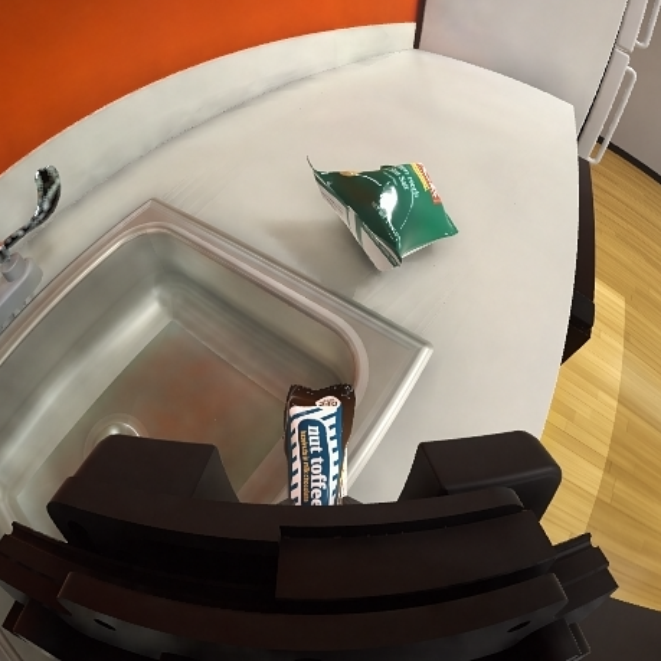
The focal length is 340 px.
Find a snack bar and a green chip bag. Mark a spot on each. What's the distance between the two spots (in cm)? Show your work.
Snack bar: pixel (323, 414), depth ≈ 15.2 cm
Green chip bag: pixel (388, 195), depth ≈ 25.3 cm
Gap in the image plane ≈ 14.8 cm
Depth gap = 25.3 - 15.2 = 10.1 cm
Straight-line distance = sqrt(gap in the image plane^2 + depth gap^2) = sqrt(14.8^2 + 10.1^2) = 17.9 cm
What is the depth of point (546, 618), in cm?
1.9
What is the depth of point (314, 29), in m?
0.580
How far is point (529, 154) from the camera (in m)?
0.476
